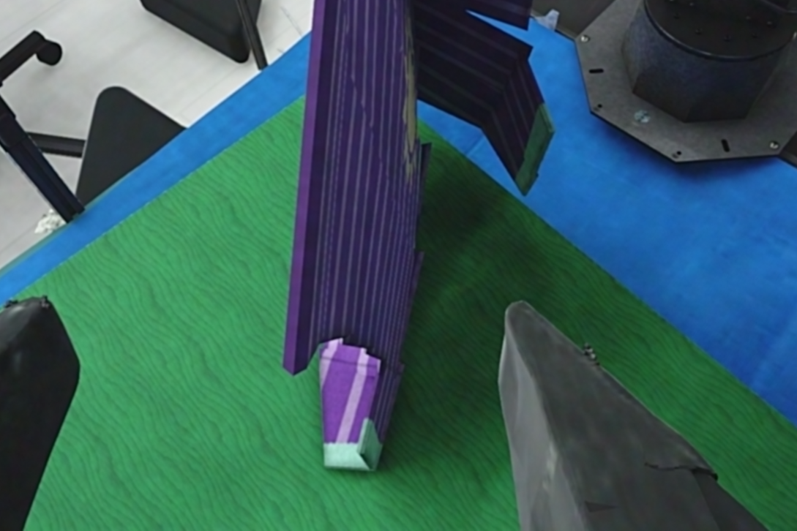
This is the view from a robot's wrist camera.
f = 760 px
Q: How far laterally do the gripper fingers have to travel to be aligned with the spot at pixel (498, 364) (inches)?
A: Should be 2.6 in to the right.
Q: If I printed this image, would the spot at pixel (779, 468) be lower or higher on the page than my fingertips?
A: In the image, the spot at pixel (779, 468) appears lower than the fingertips.
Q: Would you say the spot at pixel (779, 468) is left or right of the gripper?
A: For the spot at pixel (779, 468), it's right.
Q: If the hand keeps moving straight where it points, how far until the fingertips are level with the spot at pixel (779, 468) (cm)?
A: 18.1 cm more.
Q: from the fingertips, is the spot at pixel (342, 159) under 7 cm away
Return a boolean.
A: false
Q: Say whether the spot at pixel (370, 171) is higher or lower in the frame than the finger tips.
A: In the frame, the spot at pixel (370, 171) appears higher than the finger tips.
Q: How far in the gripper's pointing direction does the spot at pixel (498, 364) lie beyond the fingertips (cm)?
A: 24.7 cm.
